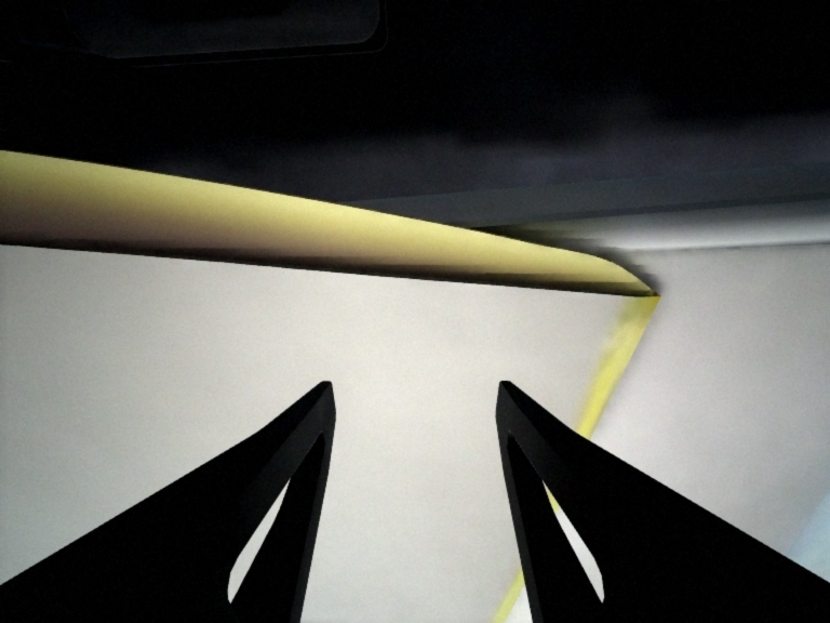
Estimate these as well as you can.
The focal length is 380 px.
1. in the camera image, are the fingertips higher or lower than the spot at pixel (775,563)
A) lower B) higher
B
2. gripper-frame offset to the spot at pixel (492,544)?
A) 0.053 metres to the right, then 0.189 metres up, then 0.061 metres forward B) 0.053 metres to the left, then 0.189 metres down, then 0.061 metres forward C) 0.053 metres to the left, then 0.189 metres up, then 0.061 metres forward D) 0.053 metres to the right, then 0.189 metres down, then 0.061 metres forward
D
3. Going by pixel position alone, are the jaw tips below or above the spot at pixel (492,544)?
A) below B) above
B
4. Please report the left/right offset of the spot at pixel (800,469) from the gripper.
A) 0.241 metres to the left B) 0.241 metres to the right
B
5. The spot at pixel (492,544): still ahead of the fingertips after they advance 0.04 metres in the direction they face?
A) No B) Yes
B
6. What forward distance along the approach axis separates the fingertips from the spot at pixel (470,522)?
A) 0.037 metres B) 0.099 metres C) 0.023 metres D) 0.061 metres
D
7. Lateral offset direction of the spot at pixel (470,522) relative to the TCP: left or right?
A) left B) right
B
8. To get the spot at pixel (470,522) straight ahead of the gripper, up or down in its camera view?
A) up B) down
B
